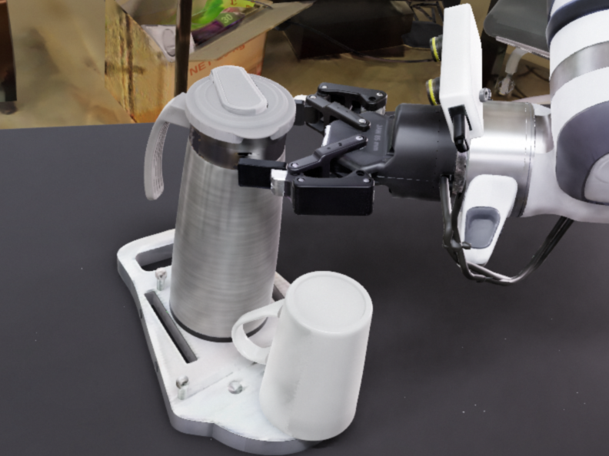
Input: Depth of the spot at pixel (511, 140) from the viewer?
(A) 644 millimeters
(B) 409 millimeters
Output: (A) 644 millimeters
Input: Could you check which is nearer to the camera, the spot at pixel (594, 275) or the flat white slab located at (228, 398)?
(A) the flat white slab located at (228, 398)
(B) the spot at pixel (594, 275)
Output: (A) the flat white slab located at (228, 398)
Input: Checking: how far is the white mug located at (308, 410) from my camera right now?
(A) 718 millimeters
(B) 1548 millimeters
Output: (A) 718 millimeters
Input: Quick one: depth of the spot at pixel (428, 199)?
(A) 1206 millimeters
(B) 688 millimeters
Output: (B) 688 millimeters
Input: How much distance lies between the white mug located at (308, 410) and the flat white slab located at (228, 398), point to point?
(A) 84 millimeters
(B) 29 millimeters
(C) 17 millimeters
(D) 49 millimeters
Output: (A) 84 millimeters
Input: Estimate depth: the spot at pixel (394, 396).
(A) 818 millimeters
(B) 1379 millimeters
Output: (A) 818 millimeters
